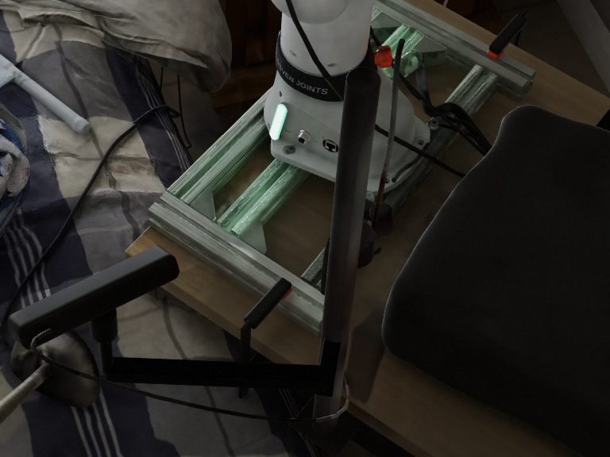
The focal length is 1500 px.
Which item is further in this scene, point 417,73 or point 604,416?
point 417,73

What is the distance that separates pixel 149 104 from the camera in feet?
7.470

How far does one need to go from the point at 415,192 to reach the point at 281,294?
273 mm

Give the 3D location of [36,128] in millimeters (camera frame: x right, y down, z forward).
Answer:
(-381, -141, 2127)

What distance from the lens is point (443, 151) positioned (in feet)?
6.637

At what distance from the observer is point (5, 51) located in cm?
221.4

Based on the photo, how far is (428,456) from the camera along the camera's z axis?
5.862 ft

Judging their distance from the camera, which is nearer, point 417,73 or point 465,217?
point 465,217

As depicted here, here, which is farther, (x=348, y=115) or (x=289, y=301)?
(x=289, y=301)

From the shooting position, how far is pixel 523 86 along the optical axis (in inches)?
81.40

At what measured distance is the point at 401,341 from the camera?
1792mm

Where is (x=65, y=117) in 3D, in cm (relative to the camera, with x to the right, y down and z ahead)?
(-34.3, -15.9, 215.2)

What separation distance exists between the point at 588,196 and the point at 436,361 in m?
0.276

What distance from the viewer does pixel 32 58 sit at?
2212 millimetres

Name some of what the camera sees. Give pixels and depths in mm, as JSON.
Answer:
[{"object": "black cable", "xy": [174, 116], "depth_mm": 2338}]

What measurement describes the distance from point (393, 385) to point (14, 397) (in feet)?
1.494

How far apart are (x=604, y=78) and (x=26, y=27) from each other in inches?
53.56

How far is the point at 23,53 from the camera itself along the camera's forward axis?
87.23 inches
